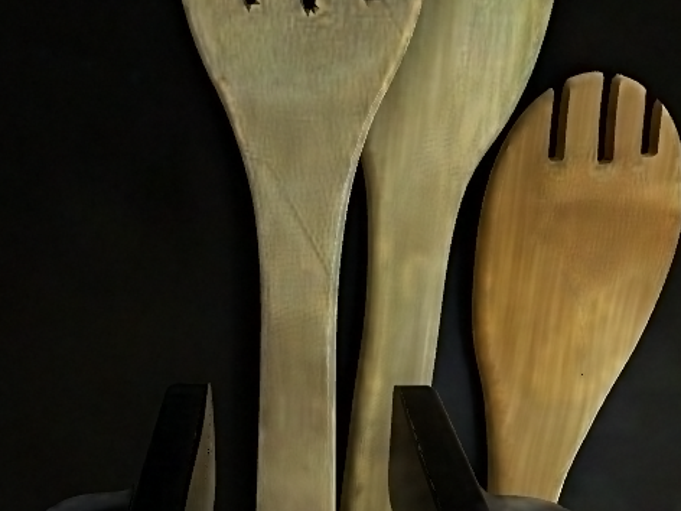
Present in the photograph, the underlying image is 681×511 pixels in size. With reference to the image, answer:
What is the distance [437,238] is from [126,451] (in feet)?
0.329

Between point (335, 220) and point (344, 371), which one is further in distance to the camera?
point (344, 371)

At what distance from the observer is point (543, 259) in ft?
0.608

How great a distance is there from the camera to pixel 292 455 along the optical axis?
17.3cm

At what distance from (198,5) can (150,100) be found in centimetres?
2.5

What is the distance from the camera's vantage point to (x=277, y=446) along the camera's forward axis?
0.565 feet

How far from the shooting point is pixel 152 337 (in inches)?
6.75

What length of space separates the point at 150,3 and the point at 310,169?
53 mm

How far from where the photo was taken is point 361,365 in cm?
18.1

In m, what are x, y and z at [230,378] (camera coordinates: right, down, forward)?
(-0.030, 0.033, 0.179)

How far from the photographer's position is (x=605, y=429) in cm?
21.1

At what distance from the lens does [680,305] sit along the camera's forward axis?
0.674ft

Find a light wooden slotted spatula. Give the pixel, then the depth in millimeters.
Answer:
(280, 94), 152 millimeters

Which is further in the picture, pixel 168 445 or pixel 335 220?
pixel 335 220

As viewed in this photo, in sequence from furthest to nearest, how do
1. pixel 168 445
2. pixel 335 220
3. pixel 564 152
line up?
pixel 564 152 > pixel 335 220 > pixel 168 445

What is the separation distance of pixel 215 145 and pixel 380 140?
0.040 m

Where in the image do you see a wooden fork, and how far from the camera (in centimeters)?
[567, 287], 19.1 centimeters

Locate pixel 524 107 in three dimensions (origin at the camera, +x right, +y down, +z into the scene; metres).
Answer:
(0.047, -0.038, 0.179)

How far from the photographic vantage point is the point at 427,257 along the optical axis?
17.6 cm
